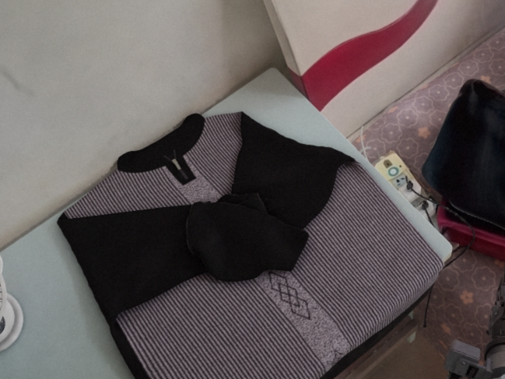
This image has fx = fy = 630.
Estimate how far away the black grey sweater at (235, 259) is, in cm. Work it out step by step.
Physical span ≈ 49.0 cm
Edges: (121, 354), (357, 160)
Span in the image = √((357 - 121)² + (354 - 160)²) = 306 px
Depth = focal length · physical span / span in the image = 630 · 49.0 / 306 = 100.9 cm
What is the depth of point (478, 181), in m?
1.18
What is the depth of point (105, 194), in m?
1.11
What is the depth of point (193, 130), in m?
1.16
